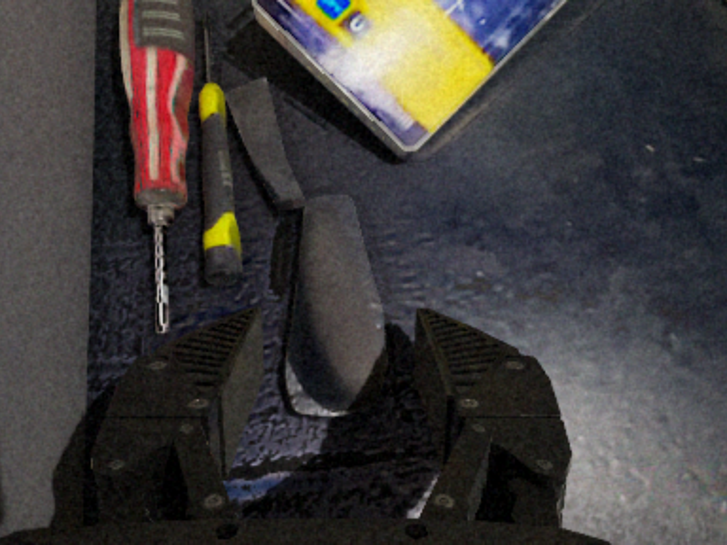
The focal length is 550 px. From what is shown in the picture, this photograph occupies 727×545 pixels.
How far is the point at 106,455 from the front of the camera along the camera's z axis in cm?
11.2

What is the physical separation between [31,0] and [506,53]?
0.615 feet

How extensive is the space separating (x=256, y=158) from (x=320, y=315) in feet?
0.253

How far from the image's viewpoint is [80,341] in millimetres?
206

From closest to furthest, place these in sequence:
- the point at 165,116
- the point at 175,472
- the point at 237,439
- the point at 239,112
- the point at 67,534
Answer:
the point at 67,534
the point at 175,472
the point at 237,439
the point at 165,116
the point at 239,112

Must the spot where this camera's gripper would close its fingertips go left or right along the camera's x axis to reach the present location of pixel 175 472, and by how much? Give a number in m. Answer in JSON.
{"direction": "left", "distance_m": 0.032}

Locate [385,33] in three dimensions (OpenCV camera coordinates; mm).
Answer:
(9, -100, 233)

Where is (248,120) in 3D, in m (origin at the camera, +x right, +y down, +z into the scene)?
(-0.051, -0.068, 0.244)

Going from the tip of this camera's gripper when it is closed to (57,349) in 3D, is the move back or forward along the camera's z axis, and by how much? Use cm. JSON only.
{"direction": "back", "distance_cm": 1.9}

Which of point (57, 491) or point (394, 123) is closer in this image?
point (57, 491)

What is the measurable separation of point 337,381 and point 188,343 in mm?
59

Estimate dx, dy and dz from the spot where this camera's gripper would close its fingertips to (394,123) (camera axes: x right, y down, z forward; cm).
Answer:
(2.2, -8.7, 2.5)

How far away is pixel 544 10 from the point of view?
239 mm

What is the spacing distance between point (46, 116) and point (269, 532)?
19.2 cm

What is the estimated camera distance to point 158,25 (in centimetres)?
23.1

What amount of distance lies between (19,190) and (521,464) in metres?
0.170

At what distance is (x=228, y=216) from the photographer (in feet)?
0.736

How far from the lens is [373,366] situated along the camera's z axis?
8.11 inches

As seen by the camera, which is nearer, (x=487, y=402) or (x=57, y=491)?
(x=487, y=402)

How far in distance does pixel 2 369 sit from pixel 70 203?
81 millimetres

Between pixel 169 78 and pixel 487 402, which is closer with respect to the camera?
pixel 487 402

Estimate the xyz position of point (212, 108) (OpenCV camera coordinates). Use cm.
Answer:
(-6.6, -7.2, 24.2)

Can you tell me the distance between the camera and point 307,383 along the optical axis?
20.3 cm

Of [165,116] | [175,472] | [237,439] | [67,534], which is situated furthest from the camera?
[165,116]

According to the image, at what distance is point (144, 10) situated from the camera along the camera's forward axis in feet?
0.761

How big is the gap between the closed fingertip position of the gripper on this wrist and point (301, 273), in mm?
31

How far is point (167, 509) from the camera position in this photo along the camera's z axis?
0.111 metres
